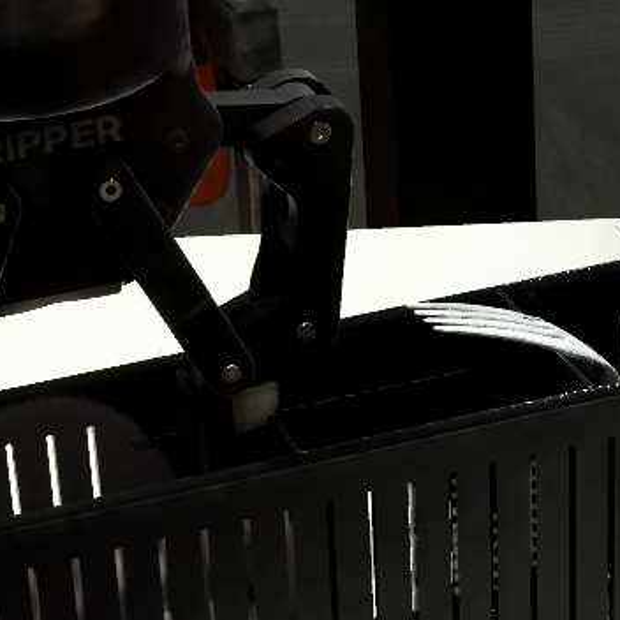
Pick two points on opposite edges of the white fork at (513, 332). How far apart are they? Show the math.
Real span ≈ 4.7 cm
Endpoints: (423, 303), (611, 365)
Span in the image = √((611 - 423)² + (365 - 303)²) = 198 px
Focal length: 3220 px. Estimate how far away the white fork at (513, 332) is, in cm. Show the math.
Distance = focal length · real span / span in the image = 3220 · 4.7 / 198 = 76.4 cm
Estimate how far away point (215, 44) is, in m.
1.207
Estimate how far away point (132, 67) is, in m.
0.663
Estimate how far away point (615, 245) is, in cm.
107.8
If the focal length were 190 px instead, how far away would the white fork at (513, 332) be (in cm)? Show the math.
Distance = focal length · real span / span in the image = 190 · 4.7 / 198 = 4.5 cm
